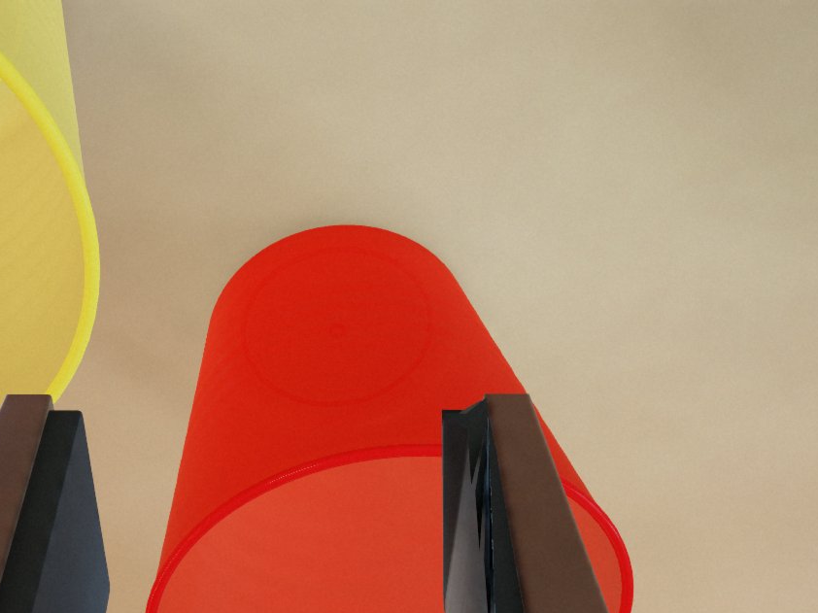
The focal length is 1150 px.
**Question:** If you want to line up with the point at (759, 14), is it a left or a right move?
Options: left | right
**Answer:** right

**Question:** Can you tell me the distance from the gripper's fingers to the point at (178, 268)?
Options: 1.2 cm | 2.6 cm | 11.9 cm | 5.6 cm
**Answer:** 11.9 cm

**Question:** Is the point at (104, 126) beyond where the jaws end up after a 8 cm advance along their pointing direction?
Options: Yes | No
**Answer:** Yes

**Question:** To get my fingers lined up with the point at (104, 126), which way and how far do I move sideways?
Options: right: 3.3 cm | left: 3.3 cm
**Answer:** left: 3.3 cm

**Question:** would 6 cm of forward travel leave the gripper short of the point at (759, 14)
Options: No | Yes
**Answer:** Yes

